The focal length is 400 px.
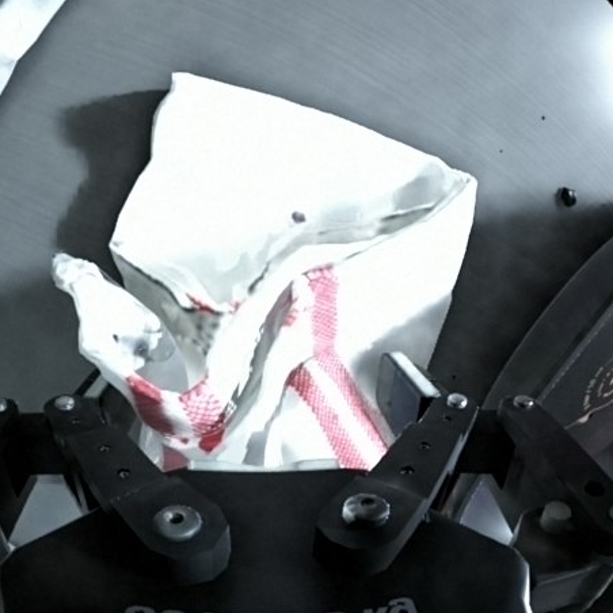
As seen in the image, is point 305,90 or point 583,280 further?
point 583,280

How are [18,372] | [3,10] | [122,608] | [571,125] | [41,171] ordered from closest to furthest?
1. [122,608]
2. [3,10]
3. [41,171]
4. [571,125]
5. [18,372]

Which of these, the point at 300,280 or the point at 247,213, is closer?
the point at 300,280

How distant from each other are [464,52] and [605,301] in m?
0.11

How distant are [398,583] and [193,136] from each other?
135mm

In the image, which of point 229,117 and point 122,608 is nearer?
point 122,608

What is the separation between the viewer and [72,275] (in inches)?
4.11

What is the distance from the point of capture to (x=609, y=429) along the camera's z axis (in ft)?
0.91

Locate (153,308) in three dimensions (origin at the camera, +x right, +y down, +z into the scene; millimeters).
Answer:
(-64, 2, 160)

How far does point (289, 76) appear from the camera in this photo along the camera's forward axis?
128 mm

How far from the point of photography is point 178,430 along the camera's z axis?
9.9 centimetres

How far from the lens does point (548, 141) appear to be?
153 mm

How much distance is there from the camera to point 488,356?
208mm

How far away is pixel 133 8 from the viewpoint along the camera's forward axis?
0.10 metres

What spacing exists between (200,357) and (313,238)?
0.239 feet

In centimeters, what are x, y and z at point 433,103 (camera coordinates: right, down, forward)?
(5.2, -7.7, 13.9)

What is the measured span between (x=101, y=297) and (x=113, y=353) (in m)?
0.02

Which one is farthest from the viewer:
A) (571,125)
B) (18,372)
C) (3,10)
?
(18,372)

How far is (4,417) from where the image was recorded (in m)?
0.08

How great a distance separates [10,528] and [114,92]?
14.4 cm

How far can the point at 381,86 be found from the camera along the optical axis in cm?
13.3

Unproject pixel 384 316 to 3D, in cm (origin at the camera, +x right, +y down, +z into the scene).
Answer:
(3.0, 0.4, 15.2)

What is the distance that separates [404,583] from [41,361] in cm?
19.4
